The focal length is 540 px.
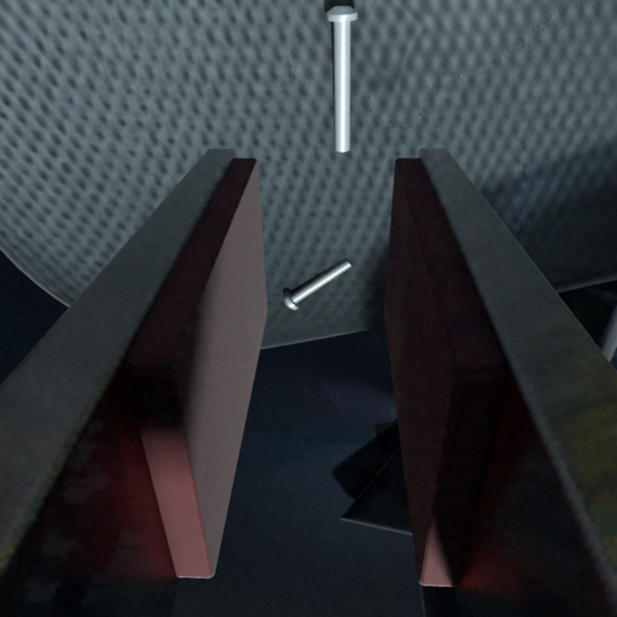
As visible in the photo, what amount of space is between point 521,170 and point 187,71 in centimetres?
9.7

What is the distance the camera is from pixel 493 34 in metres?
0.14

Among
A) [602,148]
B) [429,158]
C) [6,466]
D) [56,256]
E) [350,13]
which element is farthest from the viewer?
[56,256]

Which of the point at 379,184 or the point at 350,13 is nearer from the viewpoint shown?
the point at 350,13

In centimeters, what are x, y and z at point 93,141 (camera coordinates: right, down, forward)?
(-6.1, -4.7, 15.4)

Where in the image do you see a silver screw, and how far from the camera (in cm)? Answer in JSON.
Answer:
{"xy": [343, 43], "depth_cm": 13.4}

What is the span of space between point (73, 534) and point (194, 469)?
0.01 metres

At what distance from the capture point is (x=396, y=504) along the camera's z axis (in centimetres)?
101.8

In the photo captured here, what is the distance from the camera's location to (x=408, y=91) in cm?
14.5

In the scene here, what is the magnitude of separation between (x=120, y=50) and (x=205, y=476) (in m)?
0.13

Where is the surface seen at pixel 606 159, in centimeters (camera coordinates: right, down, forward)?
(8.5, -4.3, 15.4)

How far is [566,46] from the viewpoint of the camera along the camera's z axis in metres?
0.14

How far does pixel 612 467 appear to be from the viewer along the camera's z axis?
0.03 m

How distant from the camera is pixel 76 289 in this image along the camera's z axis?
0.18m

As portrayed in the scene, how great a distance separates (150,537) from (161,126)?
0.14 metres

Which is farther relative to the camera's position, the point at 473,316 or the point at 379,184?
the point at 379,184

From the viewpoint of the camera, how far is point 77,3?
136 mm

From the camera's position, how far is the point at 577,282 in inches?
6.97
